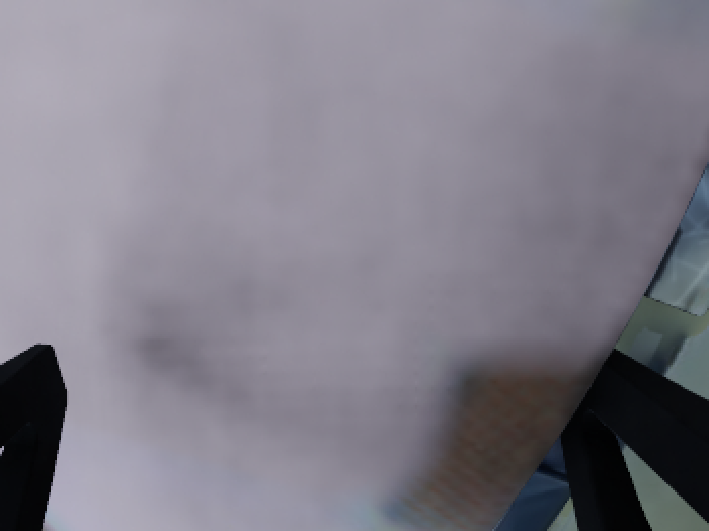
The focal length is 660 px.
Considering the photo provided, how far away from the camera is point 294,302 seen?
0.10 m

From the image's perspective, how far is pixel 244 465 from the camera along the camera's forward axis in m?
0.12

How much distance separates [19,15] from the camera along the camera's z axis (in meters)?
0.10

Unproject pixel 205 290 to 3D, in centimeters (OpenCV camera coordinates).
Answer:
(-2.5, 0.5, 11.1)

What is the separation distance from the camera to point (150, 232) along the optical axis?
11.0cm

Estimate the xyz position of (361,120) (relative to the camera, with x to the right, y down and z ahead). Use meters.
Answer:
(0.001, -0.020, 0.090)

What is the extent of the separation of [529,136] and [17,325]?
0.11 m

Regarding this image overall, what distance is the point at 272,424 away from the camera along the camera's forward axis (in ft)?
0.38

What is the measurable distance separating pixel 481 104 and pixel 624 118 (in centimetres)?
1.9

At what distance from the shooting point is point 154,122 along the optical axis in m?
0.10

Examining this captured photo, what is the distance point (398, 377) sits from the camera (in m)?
0.10

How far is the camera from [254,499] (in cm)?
12.7

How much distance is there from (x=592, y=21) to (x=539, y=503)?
0.91m

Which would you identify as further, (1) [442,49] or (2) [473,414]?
(2) [473,414]

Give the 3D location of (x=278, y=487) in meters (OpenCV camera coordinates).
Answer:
(-0.014, 0.043, 0.123)

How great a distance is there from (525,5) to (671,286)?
0.75m

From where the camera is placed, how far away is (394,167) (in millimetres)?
91

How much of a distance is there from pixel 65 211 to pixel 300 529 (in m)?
0.08
